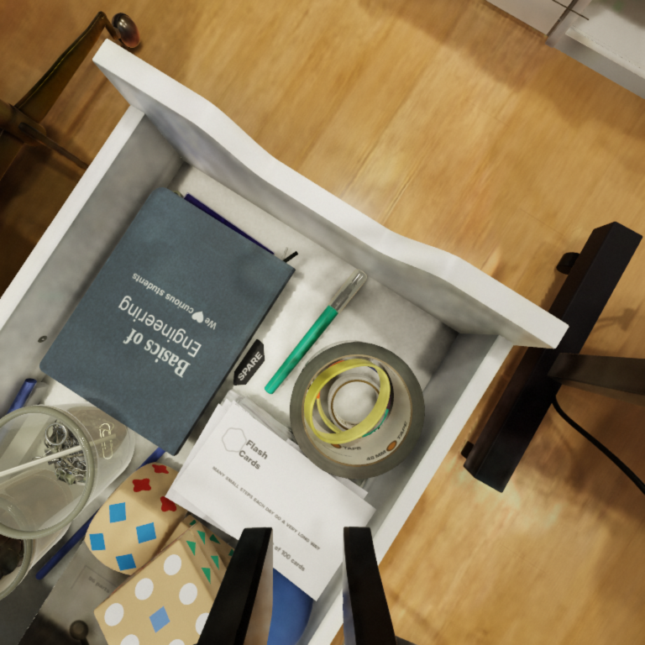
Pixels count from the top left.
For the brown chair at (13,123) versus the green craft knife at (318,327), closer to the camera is the green craft knife.
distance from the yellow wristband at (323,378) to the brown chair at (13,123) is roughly 927 mm
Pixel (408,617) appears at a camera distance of 742 mm.
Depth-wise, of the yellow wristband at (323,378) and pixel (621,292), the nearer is the yellow wristband at (323,378).
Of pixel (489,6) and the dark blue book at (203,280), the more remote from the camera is pixel (489,6).
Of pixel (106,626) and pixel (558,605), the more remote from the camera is pixel (558,605).
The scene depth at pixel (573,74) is 763 mm.
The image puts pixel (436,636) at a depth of 741 mm.
